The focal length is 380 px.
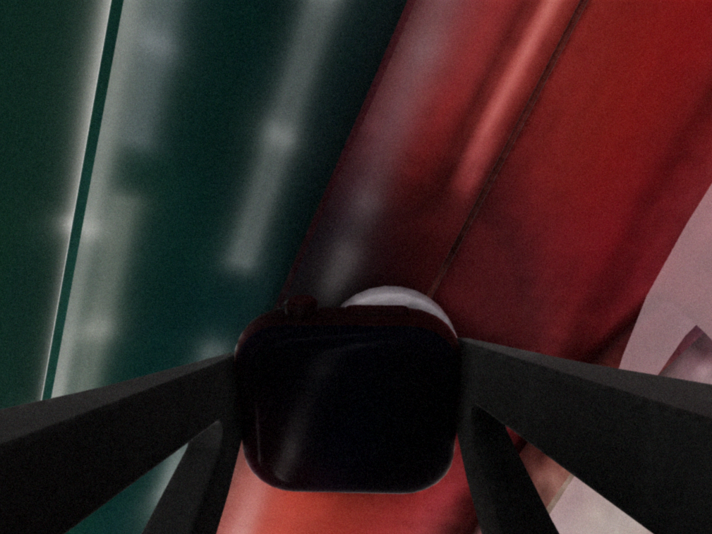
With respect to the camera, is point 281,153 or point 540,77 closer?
point 540,77

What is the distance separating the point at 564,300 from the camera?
8.3 centimetres

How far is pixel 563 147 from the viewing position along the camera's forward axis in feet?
0.243

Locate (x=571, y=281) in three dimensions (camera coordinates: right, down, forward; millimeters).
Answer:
(47, 3, 82)

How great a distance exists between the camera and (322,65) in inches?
3.86

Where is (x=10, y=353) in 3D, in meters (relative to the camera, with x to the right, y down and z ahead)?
(-0.111, 0.028, 0.122)

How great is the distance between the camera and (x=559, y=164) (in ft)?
0.246

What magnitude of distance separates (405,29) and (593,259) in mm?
60

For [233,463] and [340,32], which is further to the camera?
[340,32]

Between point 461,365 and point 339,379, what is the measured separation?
0.075 ft

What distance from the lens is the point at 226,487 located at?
0.067 m

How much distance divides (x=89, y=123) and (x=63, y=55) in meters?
0.017

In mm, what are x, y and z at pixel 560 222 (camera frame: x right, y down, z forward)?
(43, -9, 78)

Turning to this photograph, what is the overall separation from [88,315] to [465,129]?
121 millimetres

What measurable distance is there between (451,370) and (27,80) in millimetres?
128

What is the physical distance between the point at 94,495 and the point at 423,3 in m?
0.084

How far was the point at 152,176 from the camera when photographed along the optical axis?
0.106 meters

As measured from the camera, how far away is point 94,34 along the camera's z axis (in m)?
0.097

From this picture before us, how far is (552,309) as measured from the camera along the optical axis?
0.084 metres

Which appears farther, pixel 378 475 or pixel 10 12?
pixel 10 12

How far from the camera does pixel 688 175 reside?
0.248 ft
